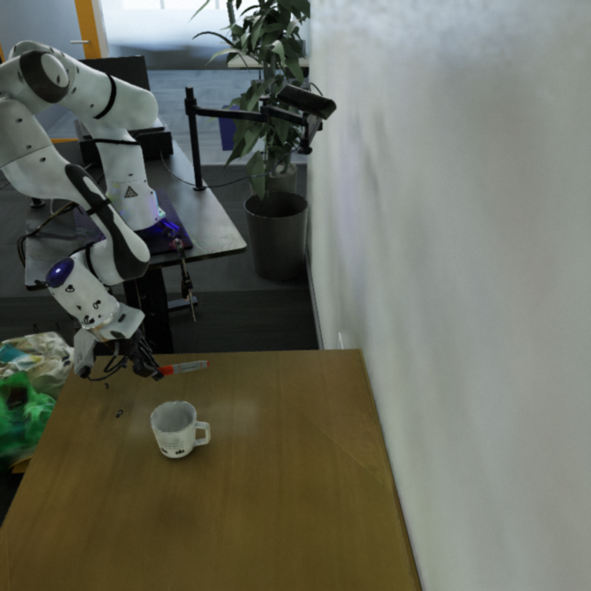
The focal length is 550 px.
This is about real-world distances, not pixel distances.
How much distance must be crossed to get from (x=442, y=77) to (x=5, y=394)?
200.8 centimetres

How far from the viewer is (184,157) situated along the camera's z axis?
7.214 feet

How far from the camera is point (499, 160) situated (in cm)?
59.9

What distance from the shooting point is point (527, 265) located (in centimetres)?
54.3

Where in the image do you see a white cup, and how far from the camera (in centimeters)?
(178, 417), 119.4 centimeters

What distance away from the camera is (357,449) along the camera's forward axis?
3.897ft

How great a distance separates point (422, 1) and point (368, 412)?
851mm

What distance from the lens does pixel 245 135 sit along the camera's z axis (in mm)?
2976

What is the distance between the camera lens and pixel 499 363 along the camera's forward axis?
61.5 centimetres

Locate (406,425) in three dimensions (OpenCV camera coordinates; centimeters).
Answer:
(21.1, 24.8, 103.5)

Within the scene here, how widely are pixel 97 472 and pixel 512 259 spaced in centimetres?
93.8

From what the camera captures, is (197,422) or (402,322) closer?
(402,322)

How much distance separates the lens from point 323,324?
247.8 centimetres

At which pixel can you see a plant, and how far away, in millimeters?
(254, 39), 2661 millimeters

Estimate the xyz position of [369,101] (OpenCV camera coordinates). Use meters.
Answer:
(0.177, -0.462, 1.300)

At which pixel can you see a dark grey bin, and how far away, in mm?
[275,254], 3058 mm

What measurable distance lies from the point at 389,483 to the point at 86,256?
781mm

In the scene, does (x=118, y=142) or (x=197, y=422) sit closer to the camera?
(x=197, y=422)

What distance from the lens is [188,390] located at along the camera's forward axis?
1.339 m

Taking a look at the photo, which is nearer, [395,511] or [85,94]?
[395,511]
